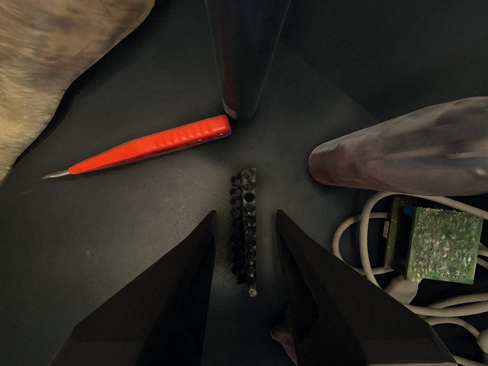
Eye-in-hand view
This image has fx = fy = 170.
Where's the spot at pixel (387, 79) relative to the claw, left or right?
Right.
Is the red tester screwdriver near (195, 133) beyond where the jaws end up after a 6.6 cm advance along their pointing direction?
No.
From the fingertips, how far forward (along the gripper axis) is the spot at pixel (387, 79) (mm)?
Roughly 39 mm.
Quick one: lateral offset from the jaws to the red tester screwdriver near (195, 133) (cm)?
Left 3.4 cm.
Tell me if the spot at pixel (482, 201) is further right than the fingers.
Yes.
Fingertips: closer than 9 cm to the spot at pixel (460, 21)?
No.
